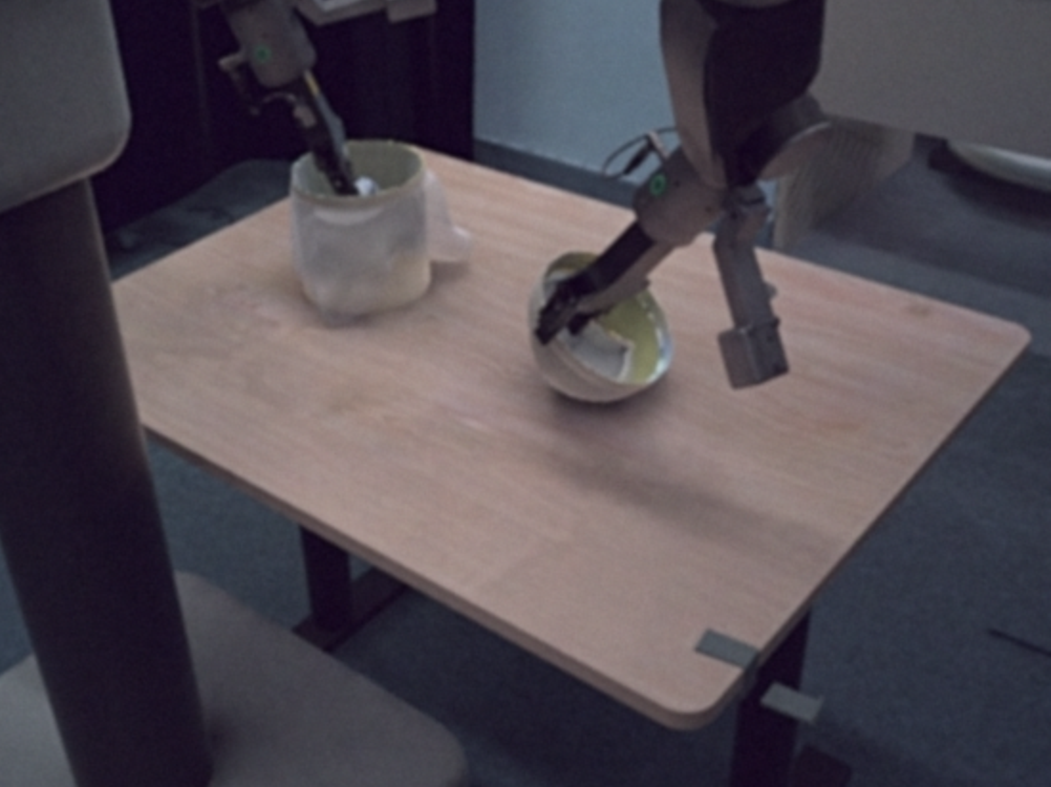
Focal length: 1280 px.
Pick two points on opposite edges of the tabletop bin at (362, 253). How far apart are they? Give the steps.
Real size ≈ 18.1 cm
Edges: (351, 141), (398, 307)
Apparent size = √((398 - 351)² + (307 - 141)²) = 173 px
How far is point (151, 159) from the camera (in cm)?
243.4
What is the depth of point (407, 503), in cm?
101.3
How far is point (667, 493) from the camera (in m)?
1.01
